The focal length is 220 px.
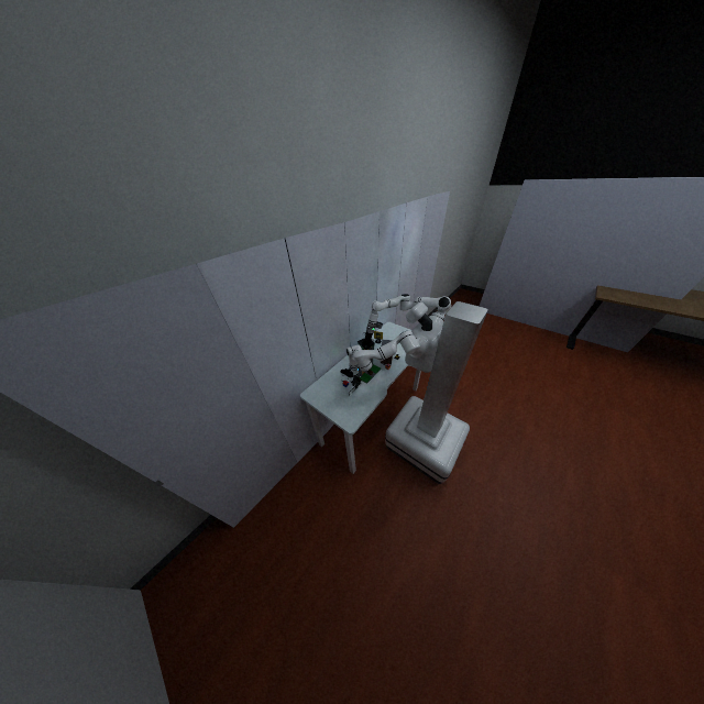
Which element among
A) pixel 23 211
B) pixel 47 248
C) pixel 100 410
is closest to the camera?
pixel 23 211

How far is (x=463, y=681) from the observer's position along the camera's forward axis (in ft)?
3.585

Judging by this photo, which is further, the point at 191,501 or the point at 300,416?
the point at 300,416

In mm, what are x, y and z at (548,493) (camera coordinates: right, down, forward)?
(1503, 1082, 1673)

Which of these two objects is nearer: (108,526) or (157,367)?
(157,367)

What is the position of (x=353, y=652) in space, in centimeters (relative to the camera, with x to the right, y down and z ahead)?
(0.9, 161.8, 117.5)

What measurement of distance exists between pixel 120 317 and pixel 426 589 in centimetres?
207.5

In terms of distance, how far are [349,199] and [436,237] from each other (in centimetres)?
129.1

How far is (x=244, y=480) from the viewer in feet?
4.939

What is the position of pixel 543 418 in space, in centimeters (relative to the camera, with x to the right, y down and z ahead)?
(188.2, 65.3, 214.2)

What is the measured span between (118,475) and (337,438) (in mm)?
1460

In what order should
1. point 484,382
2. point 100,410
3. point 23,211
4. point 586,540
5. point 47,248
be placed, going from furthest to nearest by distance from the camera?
point 484,382
point 586,540
point 100,410
point 47,248
point 23,211

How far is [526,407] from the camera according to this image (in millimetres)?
2245

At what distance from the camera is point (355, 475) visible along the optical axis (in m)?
1.843

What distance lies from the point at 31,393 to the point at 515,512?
2563 mm

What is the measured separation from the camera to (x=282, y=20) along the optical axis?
85.6 centimetres

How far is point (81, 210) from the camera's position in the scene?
682mm

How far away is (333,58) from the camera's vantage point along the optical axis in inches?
41.18

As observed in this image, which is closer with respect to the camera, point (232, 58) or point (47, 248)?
point (47, 248)

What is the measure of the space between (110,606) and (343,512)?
1.330 meters

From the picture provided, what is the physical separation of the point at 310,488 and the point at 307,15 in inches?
105.16

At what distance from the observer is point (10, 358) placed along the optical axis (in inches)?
23.21

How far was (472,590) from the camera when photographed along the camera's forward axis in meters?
1.321
